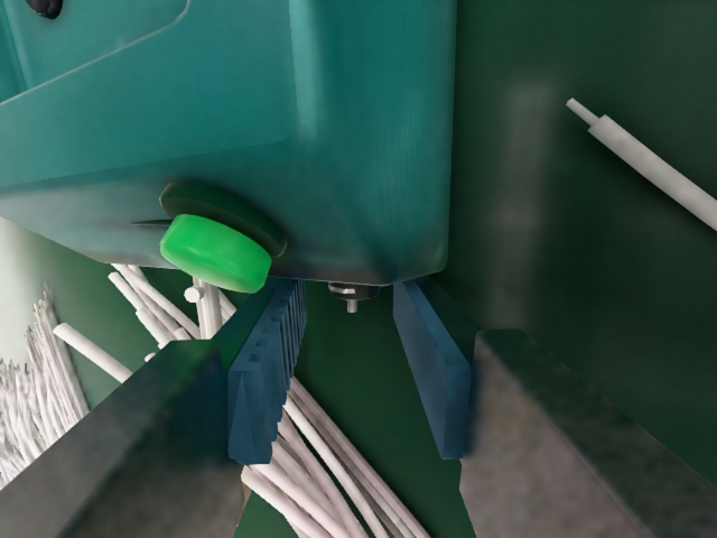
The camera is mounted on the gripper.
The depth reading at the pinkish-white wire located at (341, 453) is 5 inches.
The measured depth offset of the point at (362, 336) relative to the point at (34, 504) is 4 inches.
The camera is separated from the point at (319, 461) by 5 inches.
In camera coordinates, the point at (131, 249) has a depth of 3 inches.
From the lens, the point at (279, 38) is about 1 inch away.
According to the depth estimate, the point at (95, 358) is 4 inches from the camera.
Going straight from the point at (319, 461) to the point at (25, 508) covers 5 inches.
